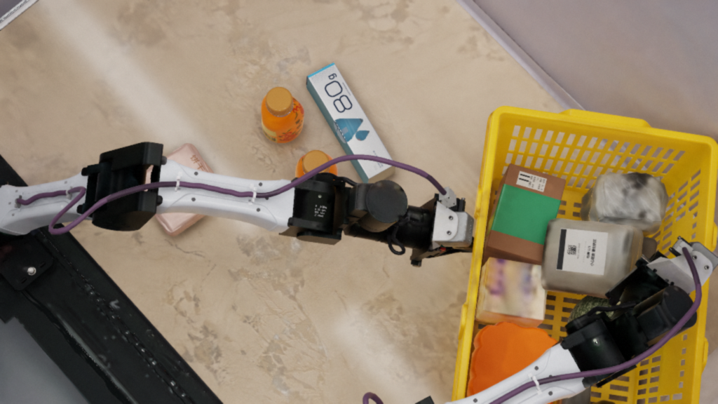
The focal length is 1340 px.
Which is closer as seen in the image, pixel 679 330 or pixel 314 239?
pixel 679 330

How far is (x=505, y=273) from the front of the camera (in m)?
1.944

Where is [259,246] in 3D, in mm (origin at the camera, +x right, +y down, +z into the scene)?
(-151, 68, 2035)

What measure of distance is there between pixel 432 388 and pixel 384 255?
0.213 metres

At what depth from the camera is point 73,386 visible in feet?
6.444

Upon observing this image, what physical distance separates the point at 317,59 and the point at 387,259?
341 mm

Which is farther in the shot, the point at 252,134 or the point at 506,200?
the point at 252,134

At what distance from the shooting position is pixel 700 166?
1.873 meters

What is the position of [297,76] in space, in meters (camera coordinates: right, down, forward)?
(-0.097, -0.198, 2.108)

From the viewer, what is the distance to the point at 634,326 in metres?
1.637

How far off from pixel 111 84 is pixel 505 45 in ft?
2.057

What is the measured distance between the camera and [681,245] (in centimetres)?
167.1

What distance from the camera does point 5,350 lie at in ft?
6.476

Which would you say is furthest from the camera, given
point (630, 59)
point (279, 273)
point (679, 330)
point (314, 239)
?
point (279, 273)

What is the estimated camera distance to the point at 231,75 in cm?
210.4

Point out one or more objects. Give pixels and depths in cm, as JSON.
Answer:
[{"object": "yellow plastic basket", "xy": [635, 134], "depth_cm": 185.0}, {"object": "orange bottle", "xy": [282, 128], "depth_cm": 201.5}]

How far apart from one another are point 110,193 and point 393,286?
0.505 meters

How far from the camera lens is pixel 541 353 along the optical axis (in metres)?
1.913
